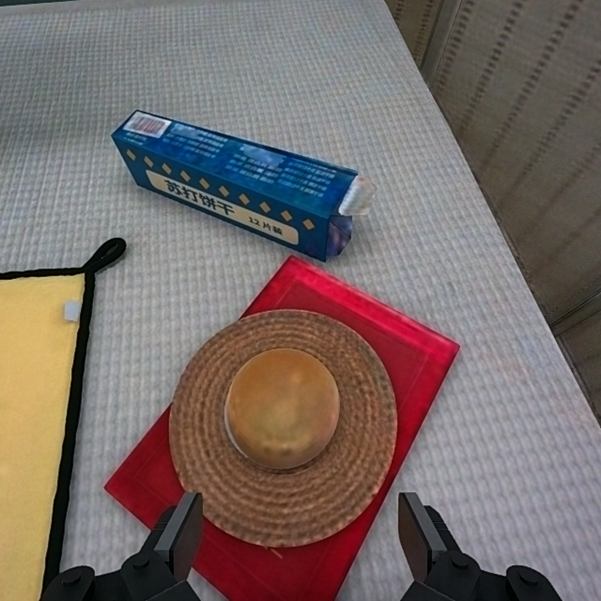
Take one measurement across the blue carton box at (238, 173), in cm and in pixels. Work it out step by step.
Real size ≈ 7.5 cm
Edges: (220, 219), (252, 141)
Size in the image = sqrt((252 - 220)^2 + (219 - 141)^2) = 84 px
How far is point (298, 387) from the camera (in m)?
0.22
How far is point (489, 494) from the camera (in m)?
0.24
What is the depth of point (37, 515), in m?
0.24
